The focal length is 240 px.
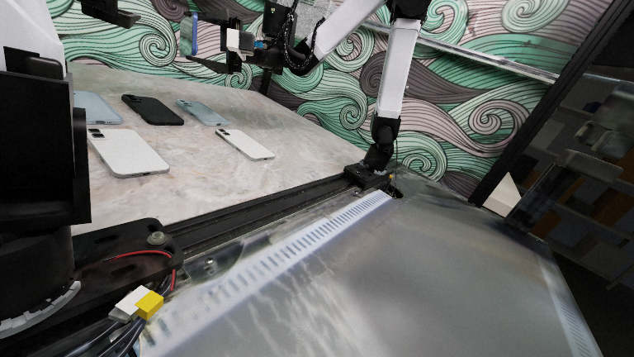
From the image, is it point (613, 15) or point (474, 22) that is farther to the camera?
point (474, 22)

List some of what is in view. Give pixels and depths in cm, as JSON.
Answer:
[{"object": "light blue phone case", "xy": [196, 110], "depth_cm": 62.7}, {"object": "black phone case", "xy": [147, 104], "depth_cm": 54.9}]

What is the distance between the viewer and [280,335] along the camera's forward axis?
219mm

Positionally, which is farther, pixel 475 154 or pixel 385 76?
pixel 475 154

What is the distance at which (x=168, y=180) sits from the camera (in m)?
0.359

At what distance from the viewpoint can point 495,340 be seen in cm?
30.4

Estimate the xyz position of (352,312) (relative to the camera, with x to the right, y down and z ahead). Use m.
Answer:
(0.039, 0.147, 0.266)

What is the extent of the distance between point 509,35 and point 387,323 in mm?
840

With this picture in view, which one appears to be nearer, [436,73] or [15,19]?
[15,19]

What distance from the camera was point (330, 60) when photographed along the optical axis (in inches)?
39.78

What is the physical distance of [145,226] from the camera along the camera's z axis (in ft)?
0.779

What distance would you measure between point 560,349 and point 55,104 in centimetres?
57.5

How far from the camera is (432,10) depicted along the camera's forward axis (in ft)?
2.559

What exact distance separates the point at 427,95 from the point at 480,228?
46.4cm

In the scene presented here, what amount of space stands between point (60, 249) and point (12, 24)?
0.123m

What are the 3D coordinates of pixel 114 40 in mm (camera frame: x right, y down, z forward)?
(-609, -413, 728)

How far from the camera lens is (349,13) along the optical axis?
0.496 m

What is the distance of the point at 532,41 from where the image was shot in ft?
2.166
